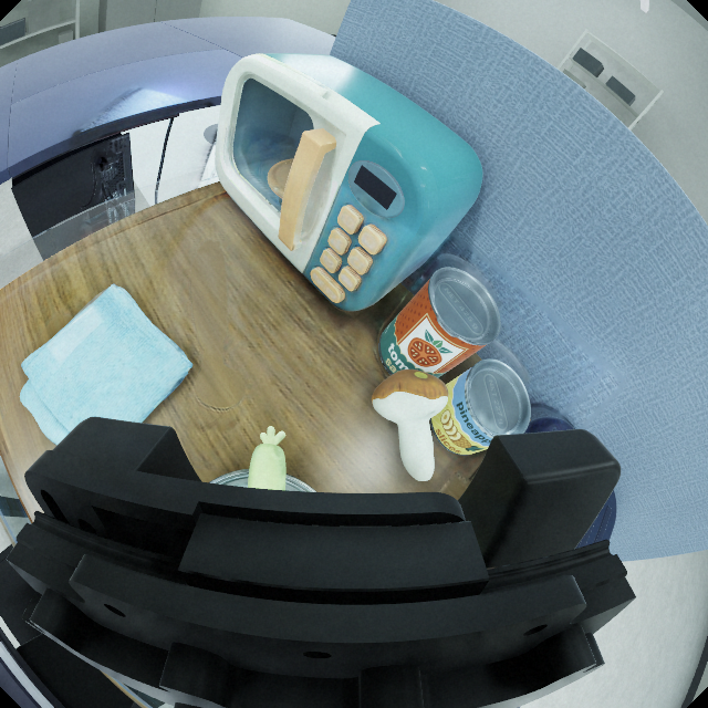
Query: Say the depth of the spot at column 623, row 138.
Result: ~13.8 cm
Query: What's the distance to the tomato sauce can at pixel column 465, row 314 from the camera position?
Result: ~23.4 cm
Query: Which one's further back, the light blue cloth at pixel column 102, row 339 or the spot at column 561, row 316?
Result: the spot at column 561, row 316
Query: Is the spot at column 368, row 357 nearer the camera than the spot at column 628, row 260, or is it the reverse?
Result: the spot at column 628, row 260
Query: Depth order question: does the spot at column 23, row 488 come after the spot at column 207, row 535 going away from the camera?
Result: yes
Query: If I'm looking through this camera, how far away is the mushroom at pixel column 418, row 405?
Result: ~23.1 cm
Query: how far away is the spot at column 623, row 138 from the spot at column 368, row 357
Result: ~26.6 cm
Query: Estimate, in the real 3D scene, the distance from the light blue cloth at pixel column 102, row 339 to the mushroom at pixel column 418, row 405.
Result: ~24.1 cm
